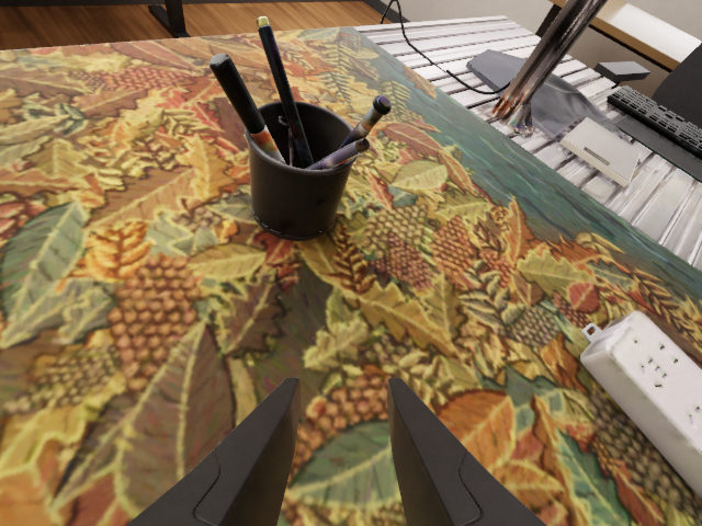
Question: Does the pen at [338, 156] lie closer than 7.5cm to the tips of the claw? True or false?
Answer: False

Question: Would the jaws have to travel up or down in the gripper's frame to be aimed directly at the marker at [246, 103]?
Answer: up

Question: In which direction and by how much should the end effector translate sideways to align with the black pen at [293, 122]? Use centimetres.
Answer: left: 4.3

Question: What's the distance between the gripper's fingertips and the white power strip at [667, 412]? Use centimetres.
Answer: 28.2

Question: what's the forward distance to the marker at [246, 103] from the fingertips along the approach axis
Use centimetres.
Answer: 14.1

